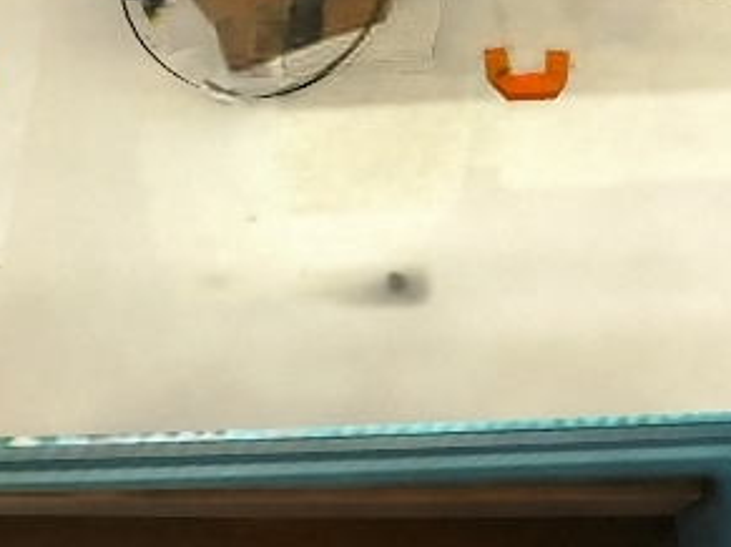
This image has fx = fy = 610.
### As seen in the photo, which lies farther from the camera: the surface at (x=604, y=518) or the surface at (x=616, y=420)?
the surface at (x=604, y=518)

### Depth reading at the surface at (x=496, y=493)?
about 13.9cm

### Hey, which is nearer the camera, the surface at (x=267, y=63) or the surface at (x=719, y=437)?
the surface at (x=719, y=437)

